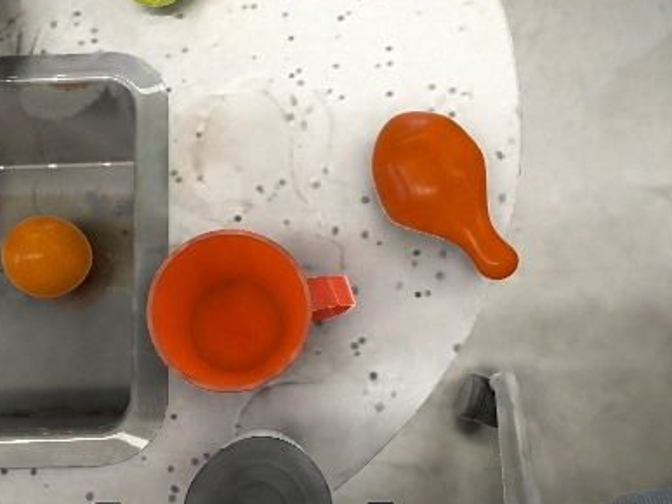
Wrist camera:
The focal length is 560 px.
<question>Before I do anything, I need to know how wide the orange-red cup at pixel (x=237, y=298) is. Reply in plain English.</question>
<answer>A gripper closing on the orange-red cup at pixel (x=237, y=298) needs an opening of about 58 mm.</answer>
